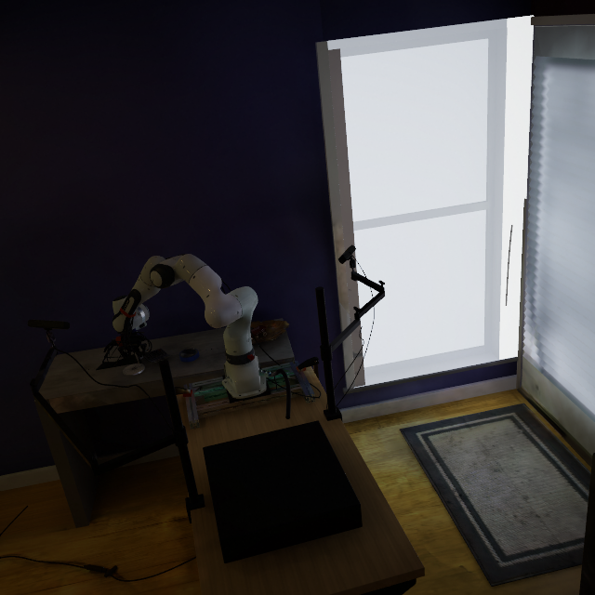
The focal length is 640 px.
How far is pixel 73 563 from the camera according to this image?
2.966 m

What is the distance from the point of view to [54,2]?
2683mm

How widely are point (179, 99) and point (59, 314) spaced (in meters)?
1.230

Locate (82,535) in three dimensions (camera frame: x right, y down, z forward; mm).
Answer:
(-1061, 1171, 3134)

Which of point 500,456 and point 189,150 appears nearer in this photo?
point 189,150

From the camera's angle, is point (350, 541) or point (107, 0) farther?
point (107, 0)

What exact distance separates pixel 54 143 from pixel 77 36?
0.478 metres

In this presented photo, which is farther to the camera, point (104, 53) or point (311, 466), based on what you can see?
point (104, 53)

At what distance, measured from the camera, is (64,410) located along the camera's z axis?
2.922 m

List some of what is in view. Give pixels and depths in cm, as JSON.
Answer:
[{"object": "door mat", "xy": [506, 466], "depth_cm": 324.4}]

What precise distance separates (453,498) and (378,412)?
2.618ft

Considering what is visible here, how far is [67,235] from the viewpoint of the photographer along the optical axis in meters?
3.066

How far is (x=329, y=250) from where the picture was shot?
10.947ft

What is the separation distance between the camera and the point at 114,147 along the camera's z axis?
2.949m

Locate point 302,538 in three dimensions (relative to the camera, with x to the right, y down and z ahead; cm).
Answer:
(1.5, 70.6, 185.9)

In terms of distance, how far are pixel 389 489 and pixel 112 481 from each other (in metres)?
1.510

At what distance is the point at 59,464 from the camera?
3.027 meters

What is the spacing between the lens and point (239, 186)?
3122 mm
